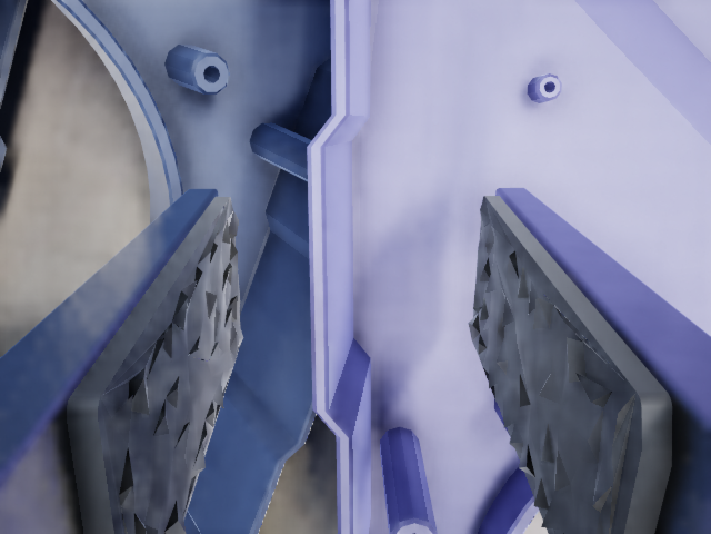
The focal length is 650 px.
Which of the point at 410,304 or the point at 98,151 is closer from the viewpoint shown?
the point at 410,304

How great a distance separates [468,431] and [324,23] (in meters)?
0.086

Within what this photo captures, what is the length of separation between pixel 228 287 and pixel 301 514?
100 millimetres

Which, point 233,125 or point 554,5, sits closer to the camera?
point 554,5

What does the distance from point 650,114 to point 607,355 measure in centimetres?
7.8

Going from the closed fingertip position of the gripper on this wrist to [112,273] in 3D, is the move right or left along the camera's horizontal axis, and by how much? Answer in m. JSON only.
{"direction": "left", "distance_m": 0.022}

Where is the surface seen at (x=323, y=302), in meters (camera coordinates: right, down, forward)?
(-0.004, 0.005, 0.087)

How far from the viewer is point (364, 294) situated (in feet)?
0.384

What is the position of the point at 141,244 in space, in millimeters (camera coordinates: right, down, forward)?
(-22, -2, 67)

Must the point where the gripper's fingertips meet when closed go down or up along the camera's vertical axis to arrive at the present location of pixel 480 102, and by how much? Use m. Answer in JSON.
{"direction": "up", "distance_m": 0.028}

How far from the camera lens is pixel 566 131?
0.110 meters

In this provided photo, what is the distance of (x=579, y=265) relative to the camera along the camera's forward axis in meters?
0.061

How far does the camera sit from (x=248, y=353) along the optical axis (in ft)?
0.483

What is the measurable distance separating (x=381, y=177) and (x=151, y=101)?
0.041 meters

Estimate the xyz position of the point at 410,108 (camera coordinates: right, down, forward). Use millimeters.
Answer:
(9, -26, 109)

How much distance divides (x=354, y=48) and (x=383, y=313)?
0.161 feet

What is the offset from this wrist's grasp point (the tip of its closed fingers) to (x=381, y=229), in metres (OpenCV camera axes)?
(0.004, -0.007, 0.022)

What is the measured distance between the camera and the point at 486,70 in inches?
4.24

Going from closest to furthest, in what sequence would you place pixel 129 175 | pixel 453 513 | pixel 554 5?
pixel 554 5 → pixel 453 513 → pixel 129 175

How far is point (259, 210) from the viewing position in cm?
14.3

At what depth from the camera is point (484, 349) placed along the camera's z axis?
0.087 meters

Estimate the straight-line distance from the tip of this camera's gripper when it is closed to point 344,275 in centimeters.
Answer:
1.3

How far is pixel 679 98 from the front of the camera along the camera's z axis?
11.0 cm

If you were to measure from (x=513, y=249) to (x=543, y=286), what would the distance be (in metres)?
0.012

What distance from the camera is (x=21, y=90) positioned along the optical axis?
15.7 cm

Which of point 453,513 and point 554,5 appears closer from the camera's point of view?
point 554,5

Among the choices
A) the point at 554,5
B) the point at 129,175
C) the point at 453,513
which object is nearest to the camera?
the point at 554,5
